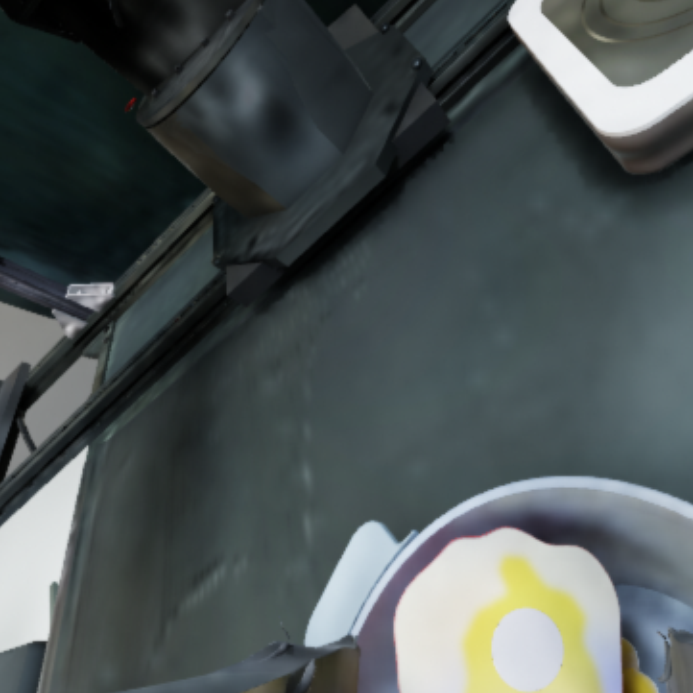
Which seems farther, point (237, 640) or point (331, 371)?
point (331, 371)

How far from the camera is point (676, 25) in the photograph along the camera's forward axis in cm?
14.8

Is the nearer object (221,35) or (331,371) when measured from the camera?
(331,371)

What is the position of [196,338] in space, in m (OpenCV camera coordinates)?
(-0.098, 0.002, 0.419)

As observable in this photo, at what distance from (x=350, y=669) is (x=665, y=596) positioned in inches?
3.46

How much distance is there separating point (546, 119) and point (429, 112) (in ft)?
0.230

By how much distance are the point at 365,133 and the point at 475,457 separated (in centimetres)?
22.6

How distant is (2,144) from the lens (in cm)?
51.1

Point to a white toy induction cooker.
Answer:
(686, 0)

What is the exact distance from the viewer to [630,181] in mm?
172

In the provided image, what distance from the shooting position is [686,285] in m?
0.131

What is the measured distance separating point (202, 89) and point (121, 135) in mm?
256

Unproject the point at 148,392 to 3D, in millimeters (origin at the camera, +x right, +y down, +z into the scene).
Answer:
(-141, 48, 445)

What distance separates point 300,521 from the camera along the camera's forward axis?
0.227 m

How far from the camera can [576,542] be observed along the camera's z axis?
3.98 inches

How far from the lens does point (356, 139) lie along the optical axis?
31.2 cm

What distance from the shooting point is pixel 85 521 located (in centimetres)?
40.3
